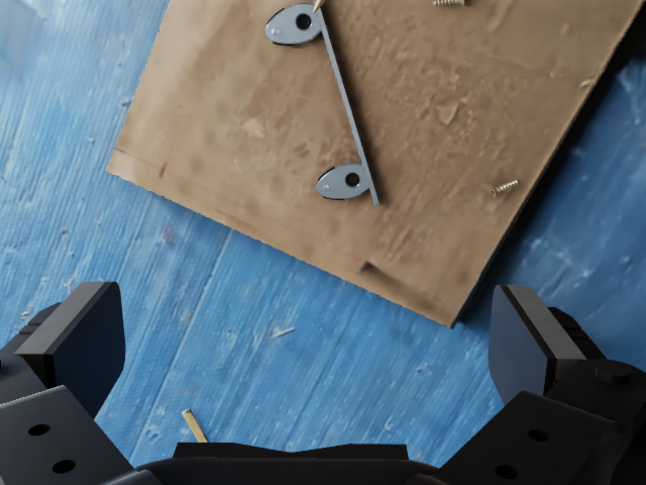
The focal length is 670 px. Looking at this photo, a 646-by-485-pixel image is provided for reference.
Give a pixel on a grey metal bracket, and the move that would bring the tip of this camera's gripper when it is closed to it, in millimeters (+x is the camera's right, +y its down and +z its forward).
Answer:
(292, 31), offset (-14, -137, 228)

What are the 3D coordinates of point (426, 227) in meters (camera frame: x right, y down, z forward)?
(0.065, -0.009, 0.422)

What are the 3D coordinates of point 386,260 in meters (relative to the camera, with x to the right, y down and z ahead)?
(0.040, 0.011, 0.429)

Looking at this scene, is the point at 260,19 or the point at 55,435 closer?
the point at 55,435

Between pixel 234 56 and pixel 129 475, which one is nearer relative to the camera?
pixel 129 475

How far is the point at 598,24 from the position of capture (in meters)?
0.382

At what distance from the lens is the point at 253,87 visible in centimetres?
39.9

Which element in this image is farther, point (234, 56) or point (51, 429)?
point (234, 56)

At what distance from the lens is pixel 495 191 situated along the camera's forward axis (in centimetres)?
40.7

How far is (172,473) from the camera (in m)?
0.083

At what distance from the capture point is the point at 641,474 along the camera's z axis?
102 mm

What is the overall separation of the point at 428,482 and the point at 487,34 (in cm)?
35.8

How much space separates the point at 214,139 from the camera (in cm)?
40.9

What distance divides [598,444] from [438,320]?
36.5 centimetres

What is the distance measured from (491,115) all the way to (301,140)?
0.376ft

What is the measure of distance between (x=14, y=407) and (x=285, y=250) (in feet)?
1.129

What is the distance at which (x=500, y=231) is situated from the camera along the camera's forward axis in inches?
16.58

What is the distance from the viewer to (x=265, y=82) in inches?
15.67
